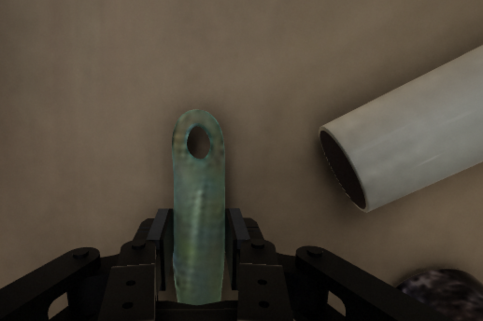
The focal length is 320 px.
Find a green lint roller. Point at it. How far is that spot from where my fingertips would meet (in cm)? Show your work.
Where the fingertips would meet: at (199, 233), depth ~ 15.1 cm
Green lint roller: at (205, 268), depth ~ 15.4 cm
Ahead = object depth - fingertip depth = 15.4 - 15.1 = 0.3 cm
Right of the fingertips ~ 0.3 cm
Down from the fingertips ~ 1.8 cm
Total distance = sqrt(ahead**2 + right**2 + down**2) = sqrt(0.3**2 + 0.3**2 + 1.8**2) = 1.8 cm
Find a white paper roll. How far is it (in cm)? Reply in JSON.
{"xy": [384, 135], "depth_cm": 12.3}
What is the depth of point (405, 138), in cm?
12.1
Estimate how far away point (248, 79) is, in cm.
15.7
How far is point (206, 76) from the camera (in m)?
0.157
